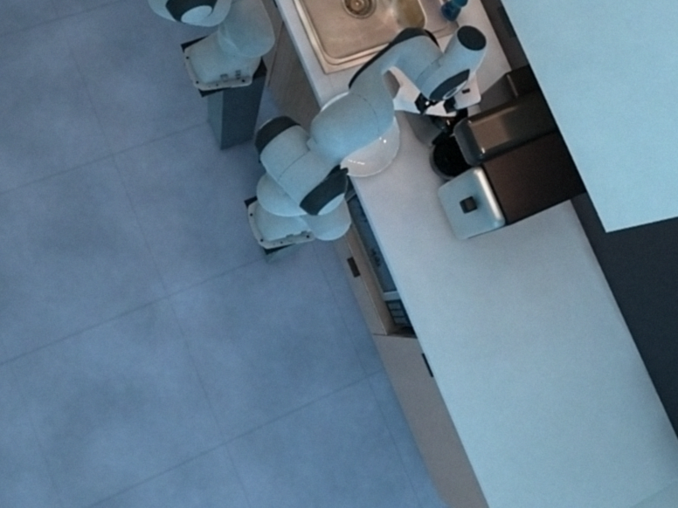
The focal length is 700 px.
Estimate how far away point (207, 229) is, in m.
2.80
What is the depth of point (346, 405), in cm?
279.2
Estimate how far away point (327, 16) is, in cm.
228.4
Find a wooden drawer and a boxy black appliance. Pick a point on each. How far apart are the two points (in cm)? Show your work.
Wooden drawer: at (371, 322), depth ≈ 266.3 cm
Boxy black appliance: at (500, 190), depth ≈ 181.9 cm
Difference in the image plane ≈ 59.1 cm
Depth difference = 266.3 − 181.9 = 84.4 cm
Distance = √(difference in the image plane² + depth difference²) = √(59.1² + 84.4²) = 103.0 cm
